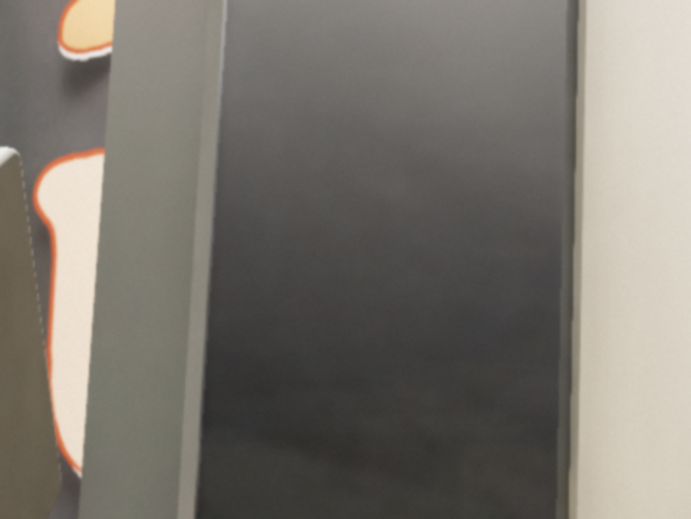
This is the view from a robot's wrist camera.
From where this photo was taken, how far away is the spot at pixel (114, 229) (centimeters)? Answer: About 12.7 cm from the camera.
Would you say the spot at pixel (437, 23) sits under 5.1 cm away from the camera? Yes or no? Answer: No
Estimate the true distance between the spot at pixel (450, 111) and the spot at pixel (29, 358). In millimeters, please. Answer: Just about 35 mm.
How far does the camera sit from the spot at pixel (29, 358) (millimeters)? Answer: Depth: 65 mm.
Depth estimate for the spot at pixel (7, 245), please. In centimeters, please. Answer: About 6.1 cm from the camera.
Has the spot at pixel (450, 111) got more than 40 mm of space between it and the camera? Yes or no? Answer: Yes
